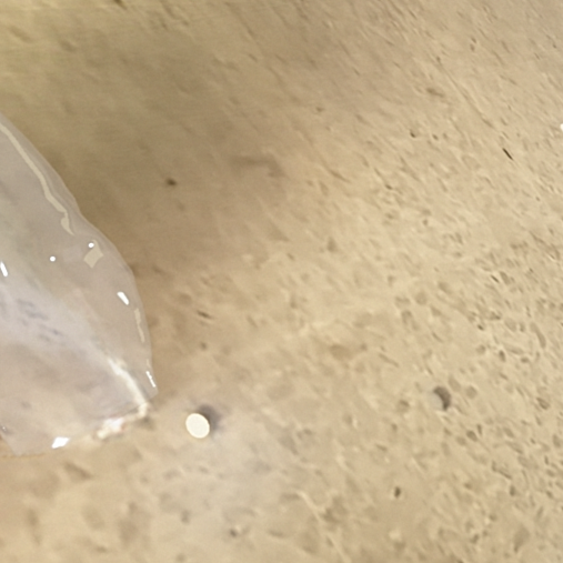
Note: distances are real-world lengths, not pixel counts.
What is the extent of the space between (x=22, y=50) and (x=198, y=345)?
14.9 cm

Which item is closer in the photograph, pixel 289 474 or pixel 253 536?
pixel 253 536

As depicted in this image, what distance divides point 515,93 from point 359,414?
34.7 centimetres

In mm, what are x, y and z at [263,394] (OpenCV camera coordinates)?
(-7, 44, 355)

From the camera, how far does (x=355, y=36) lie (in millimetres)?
561

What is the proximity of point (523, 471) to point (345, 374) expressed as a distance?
10.0cm

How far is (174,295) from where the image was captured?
0.358 metres

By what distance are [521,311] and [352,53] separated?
180mm

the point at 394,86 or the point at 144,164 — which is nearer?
the point at 144,164

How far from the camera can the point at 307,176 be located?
453 millimetres

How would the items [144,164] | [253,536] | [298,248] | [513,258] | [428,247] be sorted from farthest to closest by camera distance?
[513,258], [428,247], [298,248], [144,164], [253,536]

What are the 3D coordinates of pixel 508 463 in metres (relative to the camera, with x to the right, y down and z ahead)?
(0.102, 0.083, 0.418)

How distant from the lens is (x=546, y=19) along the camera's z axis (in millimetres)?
758

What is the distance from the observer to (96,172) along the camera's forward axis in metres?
0.371

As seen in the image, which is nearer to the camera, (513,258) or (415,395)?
(415,395)

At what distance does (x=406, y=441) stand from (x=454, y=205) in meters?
0.174

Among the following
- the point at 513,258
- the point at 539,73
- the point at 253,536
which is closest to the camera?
the point at 253,536

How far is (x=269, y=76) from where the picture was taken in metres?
0.484

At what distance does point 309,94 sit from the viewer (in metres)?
0.495

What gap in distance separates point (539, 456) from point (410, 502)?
0.095m

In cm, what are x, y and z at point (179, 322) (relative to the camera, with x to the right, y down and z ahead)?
(-3.9, 1.6, 35.1)

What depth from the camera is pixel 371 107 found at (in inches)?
20.68

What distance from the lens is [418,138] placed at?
21.08 inches
